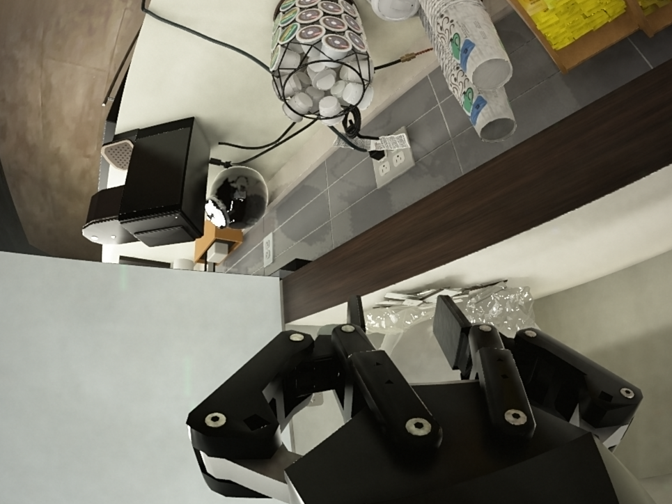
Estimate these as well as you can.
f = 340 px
**the black coffee machine at [154, 212] vs the power cable at [236, 49], which is further away**
The black coffee machine

**the coffee pod carousel at [304, 42] vs the point at [216, 354], which is further away**
The coffee pod carousel at [304, 42]

**Can you tell if the point at [508, 199] is closer to the camera than the point at [391, 442]?**
Nope

**Guess how far the point at [426, 225] is from the lens.**
Around 0.253m

**between the point at [638, 20] and the point at [657, 226] which is further from camera**
The point at [638, 20]

**Measure the black coffee machine at [154, 212] to the power cable at [236, 49], straight line.**
Around 0.438m

**Let me know the depth of the point at [3, 319].**
Around 0.229m

